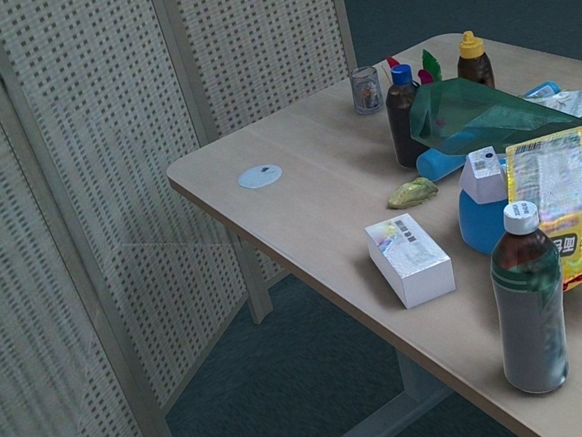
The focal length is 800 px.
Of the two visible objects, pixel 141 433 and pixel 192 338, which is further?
pixel 192 338

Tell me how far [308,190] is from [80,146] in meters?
0.509

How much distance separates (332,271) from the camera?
106.1cm

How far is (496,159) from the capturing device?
968 mm

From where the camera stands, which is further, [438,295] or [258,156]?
[258,156]

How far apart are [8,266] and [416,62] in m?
0.863

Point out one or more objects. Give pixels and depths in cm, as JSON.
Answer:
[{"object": "colourful feather toy", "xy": [429, 74], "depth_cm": 117.5}, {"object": "white box", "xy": [416, 269], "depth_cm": 94.0}, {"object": "bottle", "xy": [543, 363], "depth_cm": 76.8}]

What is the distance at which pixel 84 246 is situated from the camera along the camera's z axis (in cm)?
153.6

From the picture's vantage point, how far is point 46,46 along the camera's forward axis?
4.729 ft

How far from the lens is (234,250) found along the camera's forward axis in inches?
80.01

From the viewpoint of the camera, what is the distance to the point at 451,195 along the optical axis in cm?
114.9

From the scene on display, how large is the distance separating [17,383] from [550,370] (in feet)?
3.300

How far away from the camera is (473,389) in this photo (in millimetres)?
823

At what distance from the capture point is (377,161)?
128.8cm

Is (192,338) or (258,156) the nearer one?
(258,156)

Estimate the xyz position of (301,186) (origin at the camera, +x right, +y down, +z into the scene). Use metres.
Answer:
(0.016, -0.051, 1.277)

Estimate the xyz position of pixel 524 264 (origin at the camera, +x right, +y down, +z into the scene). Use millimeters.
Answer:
(210, 42, 714)

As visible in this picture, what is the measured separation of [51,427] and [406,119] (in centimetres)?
88.4
